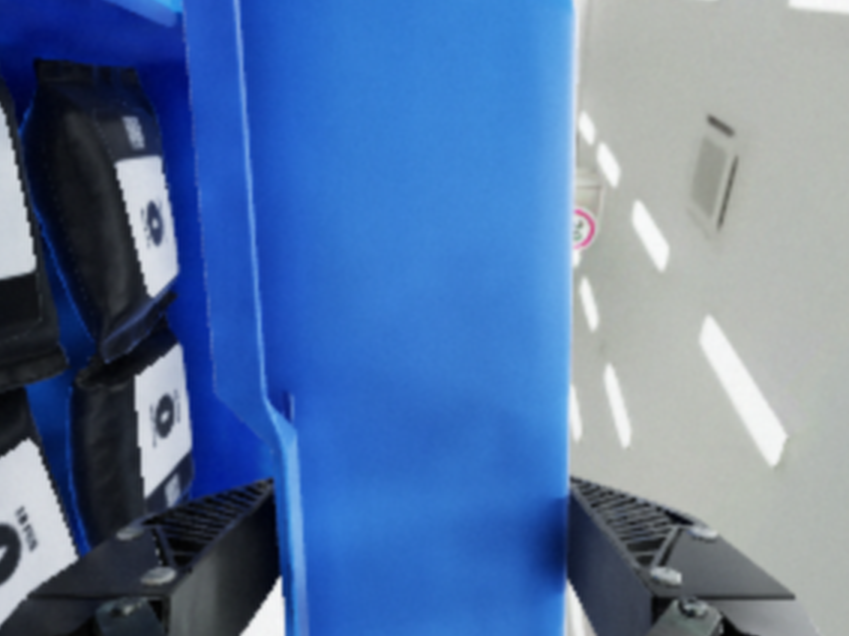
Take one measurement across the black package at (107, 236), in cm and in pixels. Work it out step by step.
Actual size ≈ 13.3 cm
Edges: (78, 63), (126, 350)
Apparent size = √((126 - 78)² + (350 - 63)²) = 291 px
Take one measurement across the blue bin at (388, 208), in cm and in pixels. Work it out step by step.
Actual size ≈ 8.1 cm
Edges: (201, 237), (573, 237)
Apparent size = 573 - 201 = 372 px
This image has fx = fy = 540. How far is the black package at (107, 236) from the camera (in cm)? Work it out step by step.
Depth = focal length · actual size / apparent size = 540 · 13.3 / 291 = 24.7 cm
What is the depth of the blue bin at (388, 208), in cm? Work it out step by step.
Depth = focal length · actual size / apparent size = 540 · 8.1 / 372 = 11.8 cm
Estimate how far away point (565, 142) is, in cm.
12.5
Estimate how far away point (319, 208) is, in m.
0.113
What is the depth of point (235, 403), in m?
0.105
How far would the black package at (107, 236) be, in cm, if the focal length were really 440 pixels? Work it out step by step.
Depth = focal length · actual size / apparent size = 440 · 13.3 / 291 = 20.1 cm
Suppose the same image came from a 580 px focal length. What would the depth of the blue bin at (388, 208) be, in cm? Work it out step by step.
Depth = focal length · actual size / apparent size = 580 · 8.1 / 372 = 12.6 cm
